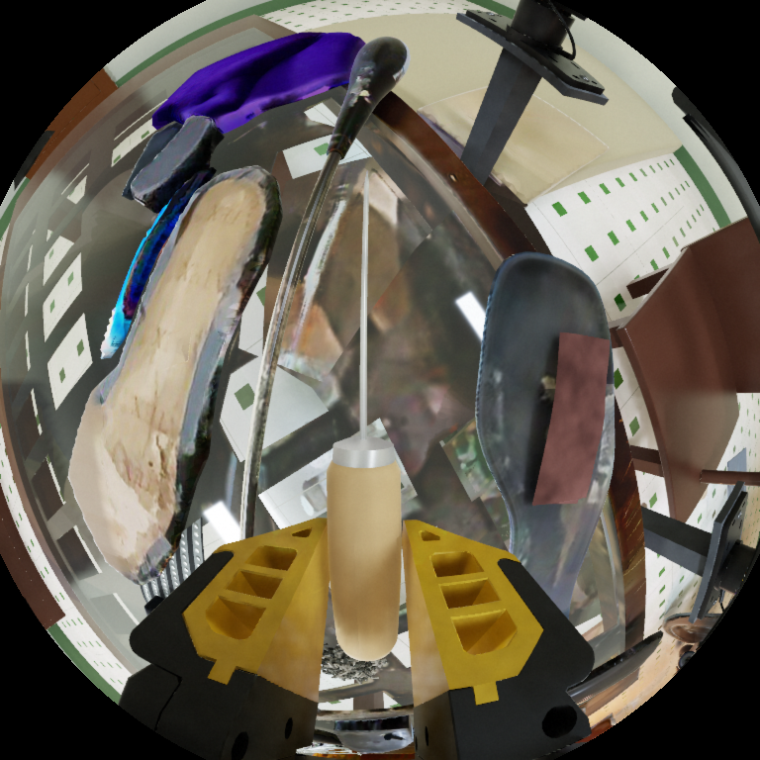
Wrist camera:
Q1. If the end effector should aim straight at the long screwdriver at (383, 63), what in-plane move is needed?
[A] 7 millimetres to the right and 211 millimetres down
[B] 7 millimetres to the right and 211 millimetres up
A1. [B] 7 millimetres to the right and 211 millimetres up

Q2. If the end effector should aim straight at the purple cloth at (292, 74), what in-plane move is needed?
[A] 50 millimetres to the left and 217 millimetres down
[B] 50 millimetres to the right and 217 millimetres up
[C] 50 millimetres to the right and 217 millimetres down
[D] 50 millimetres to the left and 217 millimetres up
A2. [D] 50 millimetres to the left and 217 millimetres up

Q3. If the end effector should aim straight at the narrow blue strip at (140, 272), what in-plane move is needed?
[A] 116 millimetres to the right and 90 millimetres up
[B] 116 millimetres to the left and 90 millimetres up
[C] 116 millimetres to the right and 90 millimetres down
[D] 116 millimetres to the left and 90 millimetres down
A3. [B] 116 millimetres to the left and 90 millimetres up

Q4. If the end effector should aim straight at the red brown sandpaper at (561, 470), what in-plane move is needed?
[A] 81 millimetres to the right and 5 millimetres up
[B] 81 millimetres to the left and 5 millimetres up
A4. [A] 81 millimetres to the right and 5 millimetres up

